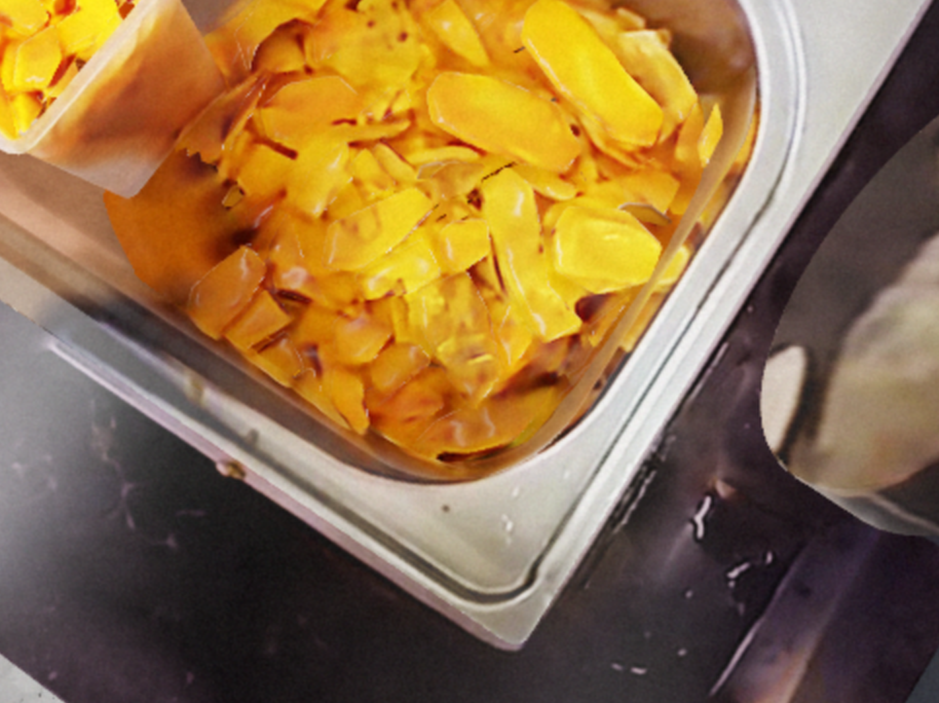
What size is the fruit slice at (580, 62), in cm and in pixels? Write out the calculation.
Real span ≈ 10.3 cm
Edge pixels: (533, 4), (646, 145)
Span in pixels = √((646 - 533)² + (145 - 4)²) = 181 px
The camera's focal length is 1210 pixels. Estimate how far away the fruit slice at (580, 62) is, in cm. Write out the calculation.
Depth = focal length × real span / span in pixels = 1210 × 10.3 / 181 = 68.9 cm
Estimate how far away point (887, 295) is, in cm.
46.3
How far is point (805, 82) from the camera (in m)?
0.570
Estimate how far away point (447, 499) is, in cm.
56.9
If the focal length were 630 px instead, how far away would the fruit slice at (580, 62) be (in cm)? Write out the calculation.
Depth = focal length × real span / span in pixels = 630 × 10.3 / 181 = 35.9 cm
